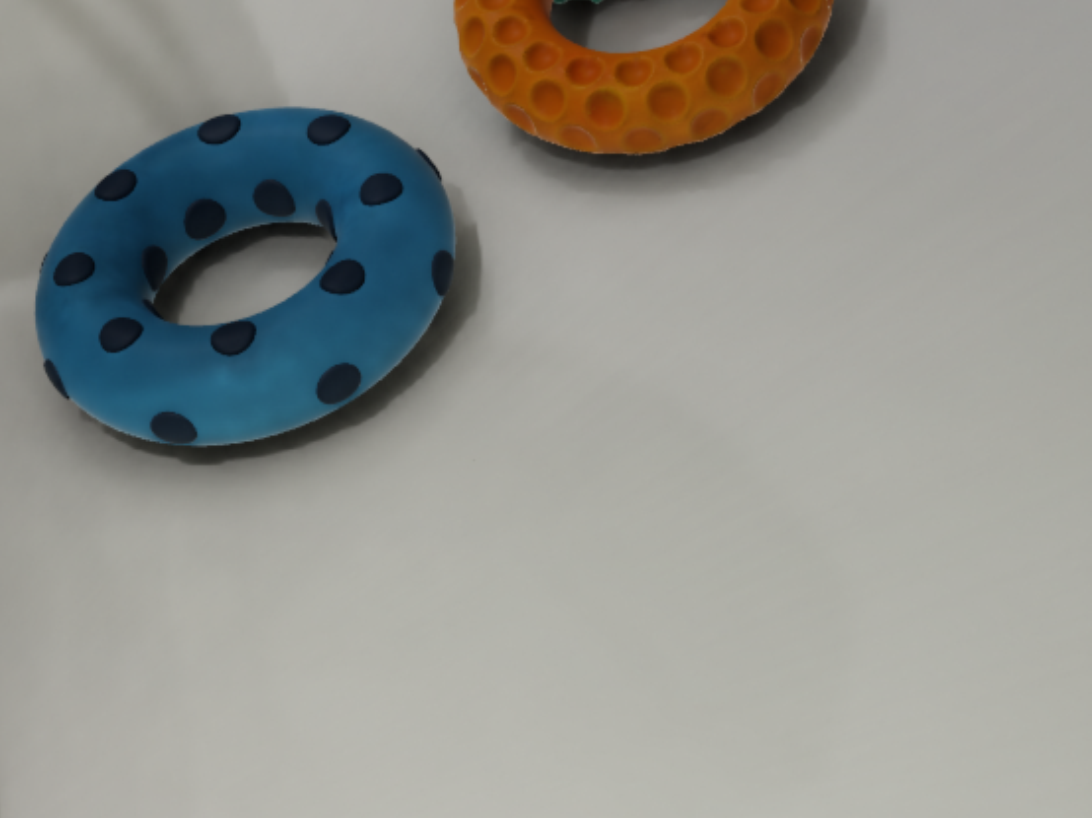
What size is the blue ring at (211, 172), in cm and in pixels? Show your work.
Actual size ≈ 9.6 cm
Edge pixels: (39, 344), (451, 207)
Size in pixels = √((451 − 39)² + (344 − 207)²) = 434 px
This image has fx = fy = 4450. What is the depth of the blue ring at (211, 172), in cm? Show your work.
Distance from the camera = focal length × actual size ÷ size in pixels = 4450 × 9.6 ÷ 434 = 98.4 cm
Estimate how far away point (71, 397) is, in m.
0.983
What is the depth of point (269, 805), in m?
0.898
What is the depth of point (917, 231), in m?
0.965
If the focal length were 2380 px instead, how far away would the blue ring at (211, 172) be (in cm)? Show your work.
Distance from the camera = focal length × actual size ÷ size in pixels = 2380 × 9.6 ÷ 434 = 52.6 cm
